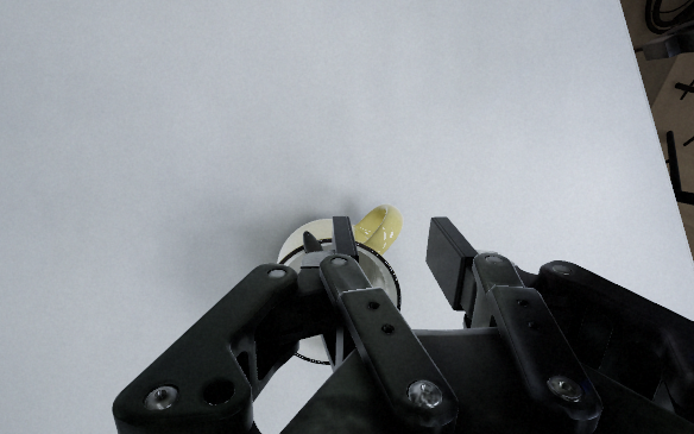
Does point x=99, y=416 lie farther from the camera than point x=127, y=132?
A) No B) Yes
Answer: B
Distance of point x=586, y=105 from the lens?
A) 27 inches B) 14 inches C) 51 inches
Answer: B
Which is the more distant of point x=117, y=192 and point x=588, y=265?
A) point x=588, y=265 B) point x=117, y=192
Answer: A
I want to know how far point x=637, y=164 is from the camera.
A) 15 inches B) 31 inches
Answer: A
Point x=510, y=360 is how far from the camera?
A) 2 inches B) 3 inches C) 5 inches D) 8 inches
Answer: B
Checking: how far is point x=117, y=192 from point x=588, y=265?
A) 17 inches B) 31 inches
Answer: A
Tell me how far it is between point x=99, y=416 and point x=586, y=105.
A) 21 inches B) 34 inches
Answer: A
